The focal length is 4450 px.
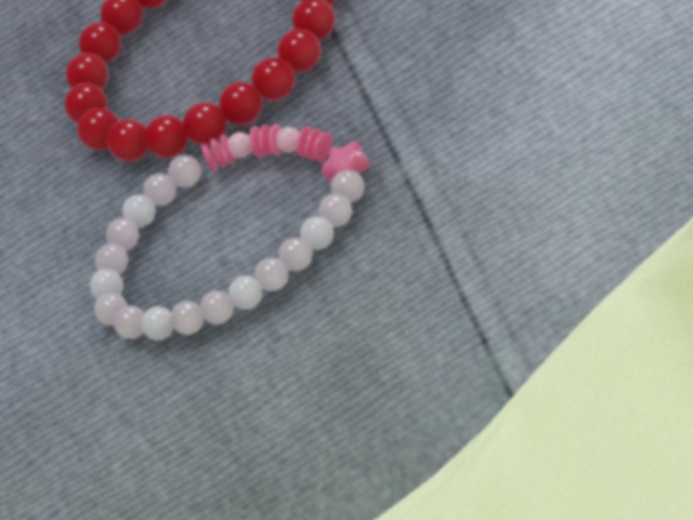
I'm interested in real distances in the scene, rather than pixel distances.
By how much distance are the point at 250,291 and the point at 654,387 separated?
6.21 inches

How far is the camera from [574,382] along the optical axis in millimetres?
831

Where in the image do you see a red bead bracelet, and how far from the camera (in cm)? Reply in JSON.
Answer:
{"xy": [125, 132], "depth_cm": 98.4}

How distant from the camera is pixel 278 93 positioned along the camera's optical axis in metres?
0.98

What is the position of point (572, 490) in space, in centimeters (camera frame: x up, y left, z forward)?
(-4.2, -4.1, 80.4)

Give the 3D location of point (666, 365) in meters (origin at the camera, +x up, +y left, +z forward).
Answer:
(-0.019, -0.058, 0.811)

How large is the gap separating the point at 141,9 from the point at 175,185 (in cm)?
5.6

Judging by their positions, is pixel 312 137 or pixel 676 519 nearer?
pixel 676 519

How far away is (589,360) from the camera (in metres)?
0.83

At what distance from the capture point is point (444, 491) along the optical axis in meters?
0.85

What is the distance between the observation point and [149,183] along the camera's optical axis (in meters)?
0.97

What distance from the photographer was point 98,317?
95.9cm

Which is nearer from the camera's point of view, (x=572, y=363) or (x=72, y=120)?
(x=572, y=363)

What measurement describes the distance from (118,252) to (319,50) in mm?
66

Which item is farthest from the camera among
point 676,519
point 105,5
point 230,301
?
point 105,5

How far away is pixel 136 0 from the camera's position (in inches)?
39.88

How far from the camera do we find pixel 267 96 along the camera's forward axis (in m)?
0.98

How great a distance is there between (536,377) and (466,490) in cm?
2.8
